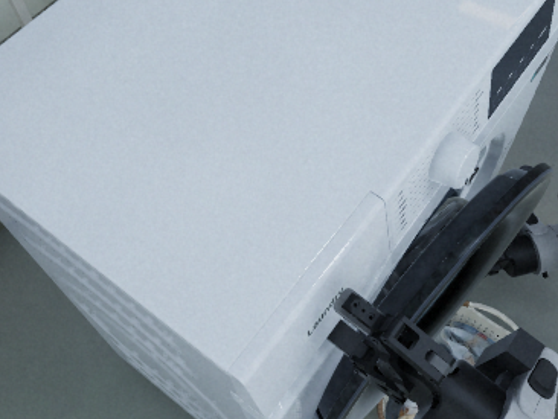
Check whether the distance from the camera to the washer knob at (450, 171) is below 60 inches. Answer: yes
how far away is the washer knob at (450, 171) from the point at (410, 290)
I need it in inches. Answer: Around 6.2 inches, point to point.
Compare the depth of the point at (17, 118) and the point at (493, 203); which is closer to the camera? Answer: That would be the point at (17, 118).
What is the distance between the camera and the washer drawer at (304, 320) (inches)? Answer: Approximately 23.2 inches.
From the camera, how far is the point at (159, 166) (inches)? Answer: 25.0 inches.
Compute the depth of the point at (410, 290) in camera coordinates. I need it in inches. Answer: I'd estimate 29.5 inches.
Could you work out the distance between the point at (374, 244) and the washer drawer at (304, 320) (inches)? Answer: About 4.1 inches apart.
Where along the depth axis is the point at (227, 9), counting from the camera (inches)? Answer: 28.2 inches.
